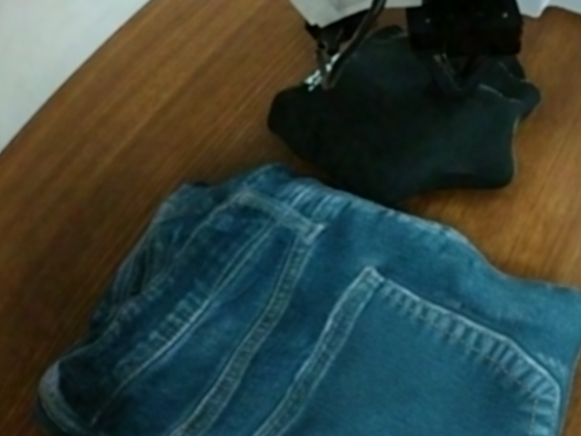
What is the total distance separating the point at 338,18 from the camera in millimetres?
337

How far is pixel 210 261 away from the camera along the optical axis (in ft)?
1.179

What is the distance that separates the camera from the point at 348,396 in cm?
29.7

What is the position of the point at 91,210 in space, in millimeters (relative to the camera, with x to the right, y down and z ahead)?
(-166, -6, 472)

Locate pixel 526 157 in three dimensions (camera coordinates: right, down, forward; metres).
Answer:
(0.169, -0.044, 0.397)

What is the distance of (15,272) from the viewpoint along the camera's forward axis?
1.505 ft

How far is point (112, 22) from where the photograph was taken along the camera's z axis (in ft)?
1.993

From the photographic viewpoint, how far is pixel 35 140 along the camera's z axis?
54.6 centimetres

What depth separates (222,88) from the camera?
51.3 centimetres

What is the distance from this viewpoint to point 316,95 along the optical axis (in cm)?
42.5

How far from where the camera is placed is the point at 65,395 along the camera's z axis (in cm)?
30.7

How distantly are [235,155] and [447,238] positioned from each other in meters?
0.203

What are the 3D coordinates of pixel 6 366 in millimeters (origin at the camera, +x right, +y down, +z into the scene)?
(-224, 109, 411)

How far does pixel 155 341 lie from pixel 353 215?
0.457 feet
